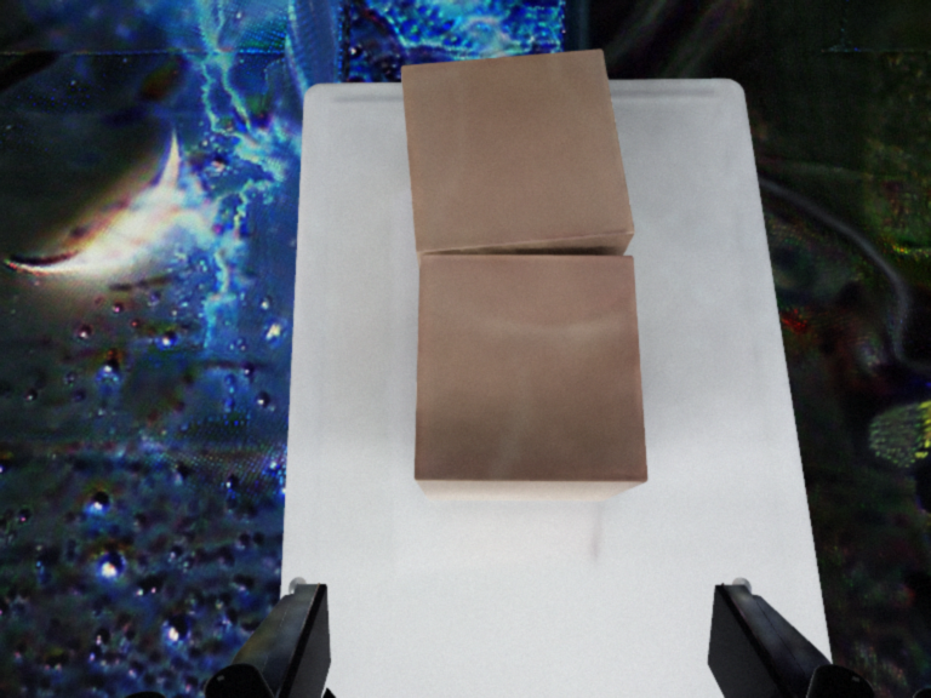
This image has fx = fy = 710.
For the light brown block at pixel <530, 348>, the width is 5.6 cm.
